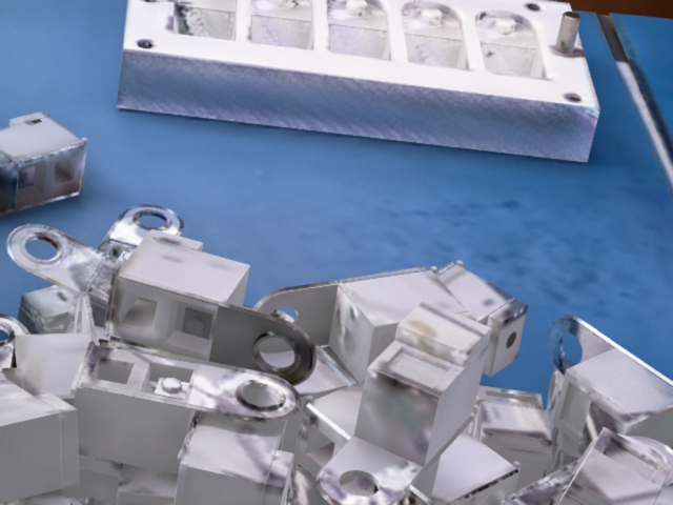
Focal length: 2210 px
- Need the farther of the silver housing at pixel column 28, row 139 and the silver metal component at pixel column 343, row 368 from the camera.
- The silver housing
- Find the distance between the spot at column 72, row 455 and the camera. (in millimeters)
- 444mm
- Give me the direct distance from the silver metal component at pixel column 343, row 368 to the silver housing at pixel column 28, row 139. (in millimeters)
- 173mm
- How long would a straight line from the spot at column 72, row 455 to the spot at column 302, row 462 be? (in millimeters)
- 48mm
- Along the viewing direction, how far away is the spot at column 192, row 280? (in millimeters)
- 460mm
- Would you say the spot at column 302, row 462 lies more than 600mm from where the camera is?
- No
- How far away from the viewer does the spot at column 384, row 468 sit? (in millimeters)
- 435mm
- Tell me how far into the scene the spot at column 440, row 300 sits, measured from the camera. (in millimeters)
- 492mm
